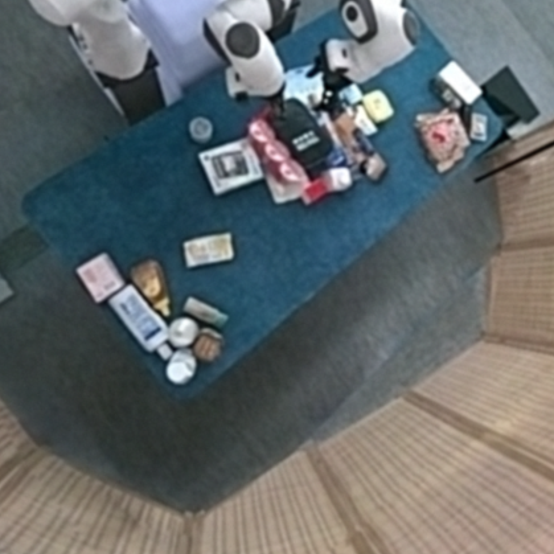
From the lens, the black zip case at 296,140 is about 1.2 meters away.
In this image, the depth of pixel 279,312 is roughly 1.3 meters.
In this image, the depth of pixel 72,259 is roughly 1.2 meters.
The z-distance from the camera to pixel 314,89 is 1.3 meters.
